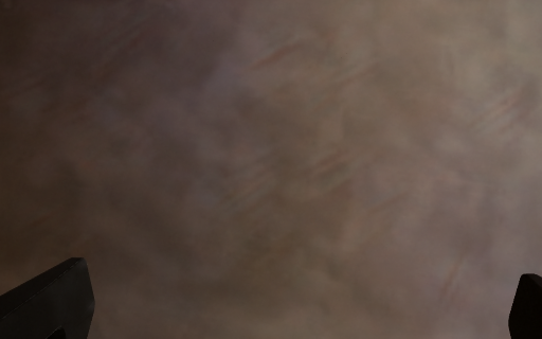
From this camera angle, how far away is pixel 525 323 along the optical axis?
0.361ft

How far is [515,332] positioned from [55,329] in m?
0.091

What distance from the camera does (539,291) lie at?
0.104 meters

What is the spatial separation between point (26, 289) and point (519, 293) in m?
0.094

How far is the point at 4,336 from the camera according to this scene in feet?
0.287

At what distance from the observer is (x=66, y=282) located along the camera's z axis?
0.355 ft

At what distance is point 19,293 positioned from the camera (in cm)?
9.6

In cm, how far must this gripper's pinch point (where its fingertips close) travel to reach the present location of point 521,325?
4.5

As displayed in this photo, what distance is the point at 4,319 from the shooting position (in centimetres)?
8.7

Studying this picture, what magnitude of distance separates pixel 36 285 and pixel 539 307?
0.092 m

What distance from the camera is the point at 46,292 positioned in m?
0.100

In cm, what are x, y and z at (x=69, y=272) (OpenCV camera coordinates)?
(-3.9, 2.0, 11.0)

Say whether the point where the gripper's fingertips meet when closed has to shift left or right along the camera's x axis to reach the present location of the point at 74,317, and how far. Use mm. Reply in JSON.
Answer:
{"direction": "left", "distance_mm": 45}

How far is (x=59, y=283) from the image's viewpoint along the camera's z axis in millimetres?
105

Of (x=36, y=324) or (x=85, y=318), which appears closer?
(x=36, y=324)

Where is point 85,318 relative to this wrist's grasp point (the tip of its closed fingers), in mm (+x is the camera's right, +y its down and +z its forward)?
(-45, 6, 0)

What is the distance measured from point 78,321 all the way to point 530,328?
0.089m

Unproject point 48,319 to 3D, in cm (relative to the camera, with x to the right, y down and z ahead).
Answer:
(-4.0, 2.7, 10.1)

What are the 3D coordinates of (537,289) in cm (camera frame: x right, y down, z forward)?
(5.0, 2.2, 10.5)

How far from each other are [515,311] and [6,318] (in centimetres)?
9.6

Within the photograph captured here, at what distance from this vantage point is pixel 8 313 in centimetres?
8.9
